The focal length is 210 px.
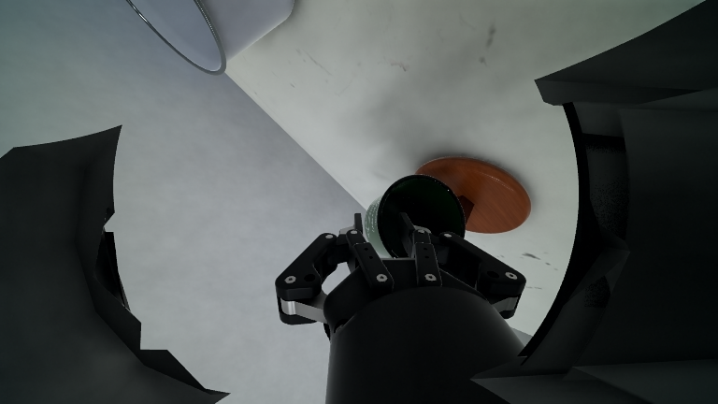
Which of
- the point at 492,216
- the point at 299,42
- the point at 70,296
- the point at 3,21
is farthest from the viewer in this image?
the point at 3,21

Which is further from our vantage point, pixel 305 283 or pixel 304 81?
pixel 304 81

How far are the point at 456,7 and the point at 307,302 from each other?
0.702 feet

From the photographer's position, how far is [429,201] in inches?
10.36

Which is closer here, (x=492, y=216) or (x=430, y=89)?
(x=430, y=89)

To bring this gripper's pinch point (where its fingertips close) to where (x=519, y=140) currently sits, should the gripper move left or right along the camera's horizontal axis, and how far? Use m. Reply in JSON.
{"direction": "right", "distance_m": 0.130}

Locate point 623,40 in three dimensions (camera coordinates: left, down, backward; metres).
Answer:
(-0.152, -0.093, -0.123)

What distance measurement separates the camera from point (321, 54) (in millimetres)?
241

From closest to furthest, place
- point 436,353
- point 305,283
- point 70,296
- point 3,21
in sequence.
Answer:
point 70,296 < point 436,353 < point 305,283 < point 3,21

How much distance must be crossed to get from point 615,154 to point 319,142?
41.4 cm

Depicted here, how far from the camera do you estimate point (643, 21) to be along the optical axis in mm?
114

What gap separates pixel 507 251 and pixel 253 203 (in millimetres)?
563

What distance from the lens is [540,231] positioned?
0.280m

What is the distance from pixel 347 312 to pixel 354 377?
0.121 ft

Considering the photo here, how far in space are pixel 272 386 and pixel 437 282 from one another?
2.315 feet

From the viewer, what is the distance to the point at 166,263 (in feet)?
1.505

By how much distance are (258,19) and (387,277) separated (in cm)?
22.7

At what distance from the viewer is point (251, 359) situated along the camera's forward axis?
546mm

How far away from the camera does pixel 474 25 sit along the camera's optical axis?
0.500ft

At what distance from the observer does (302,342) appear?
0.622 metres

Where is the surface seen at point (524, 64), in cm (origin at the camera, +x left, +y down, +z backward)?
(-12.0, -10.0, -15.4)

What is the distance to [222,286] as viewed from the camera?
51.5cm

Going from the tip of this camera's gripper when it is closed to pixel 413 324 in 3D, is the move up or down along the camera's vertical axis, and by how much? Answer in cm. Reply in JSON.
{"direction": "down", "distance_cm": 1.7}

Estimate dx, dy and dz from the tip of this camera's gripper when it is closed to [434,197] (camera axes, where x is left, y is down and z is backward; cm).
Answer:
(-6.8, -2.4, -4.0)

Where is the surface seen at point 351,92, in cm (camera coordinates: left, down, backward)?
(1.0, -13.5, -26.2)

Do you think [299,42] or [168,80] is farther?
[168,80]

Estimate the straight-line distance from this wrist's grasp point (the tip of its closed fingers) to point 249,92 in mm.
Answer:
359
